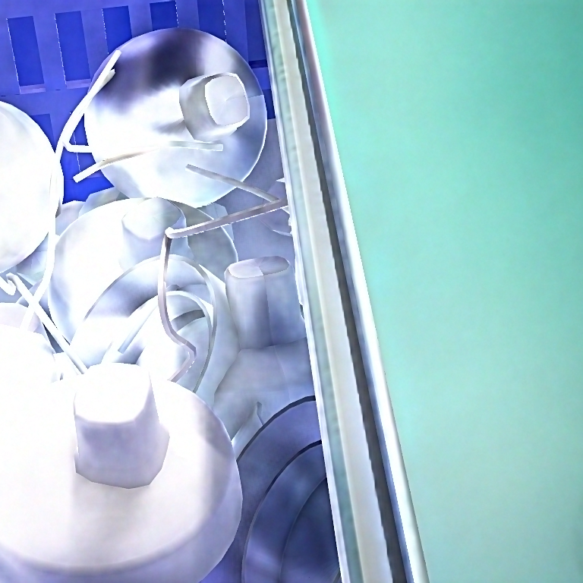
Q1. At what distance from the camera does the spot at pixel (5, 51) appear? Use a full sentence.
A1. Looking through the camera, the spot at pixel (5, 51) is about 100.5 centimeters away.

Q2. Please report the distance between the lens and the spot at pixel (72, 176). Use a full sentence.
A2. From where the picture was taken, the spot at pixel (72, 176) is about 107.6 centimeters away.

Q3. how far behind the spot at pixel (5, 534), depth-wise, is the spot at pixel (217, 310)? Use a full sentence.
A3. Depth-wise, the spot at pixel (217, 310) exceeds the spot at pixel (5, 534) by 14.6 centimeters.

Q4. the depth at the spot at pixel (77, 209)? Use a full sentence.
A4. The camera's distance to the spot at pixel (77, 209) comes out to 105.5 centimeters.

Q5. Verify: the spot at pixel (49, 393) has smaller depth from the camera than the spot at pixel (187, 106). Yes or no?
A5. Yes

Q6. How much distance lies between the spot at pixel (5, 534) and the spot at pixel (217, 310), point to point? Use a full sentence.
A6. The distance of the spot at pixel (5, 534) from the spot at pixel (217, 310) is about 18.3 centimeters.

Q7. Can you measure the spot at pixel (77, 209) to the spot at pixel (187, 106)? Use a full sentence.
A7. Taking depth into account, the spot at pixel (77, 209) and the spot at pixel (187, 106) are 13.1 centimeters apart.

